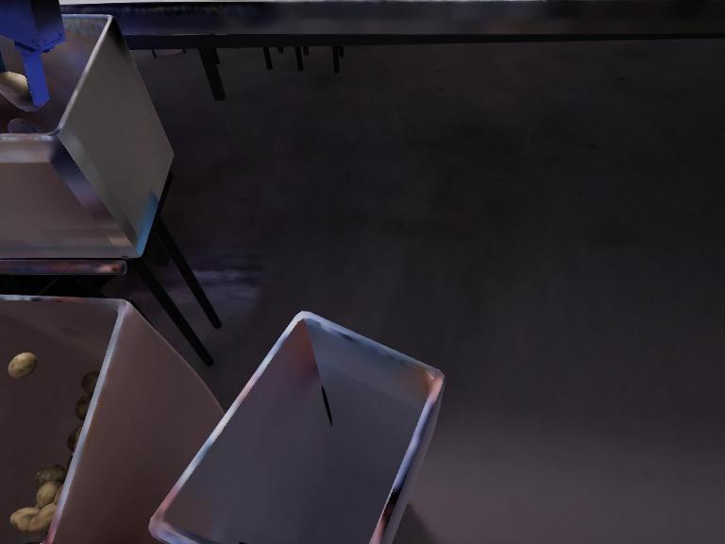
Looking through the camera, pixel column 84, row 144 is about 0.58 metres away.
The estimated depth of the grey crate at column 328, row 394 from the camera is 0.75 metres.
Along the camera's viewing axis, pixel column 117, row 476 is 0.53 metres out.
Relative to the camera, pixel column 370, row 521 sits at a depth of 0.98 metres.
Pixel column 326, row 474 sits 0.97 metres from the camera.
